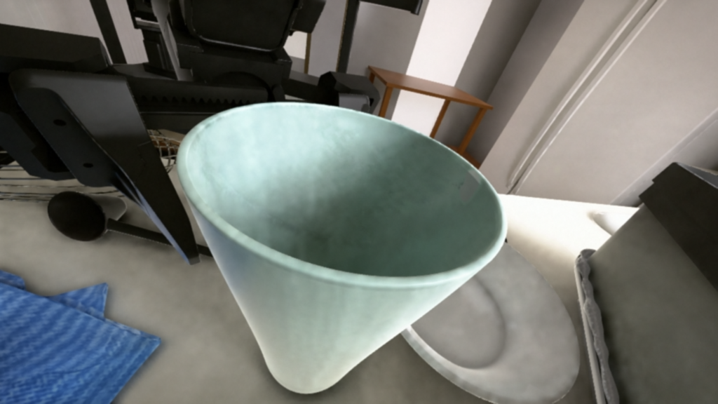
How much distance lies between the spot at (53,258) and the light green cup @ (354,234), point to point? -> About 19.1 cm.
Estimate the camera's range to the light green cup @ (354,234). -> About 13.6 cm.
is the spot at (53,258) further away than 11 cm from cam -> Yes.
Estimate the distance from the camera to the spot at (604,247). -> About 19.5 cm.
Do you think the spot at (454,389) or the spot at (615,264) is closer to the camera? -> The spot at (454,389).
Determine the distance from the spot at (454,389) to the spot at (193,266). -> About 18.9 cm.
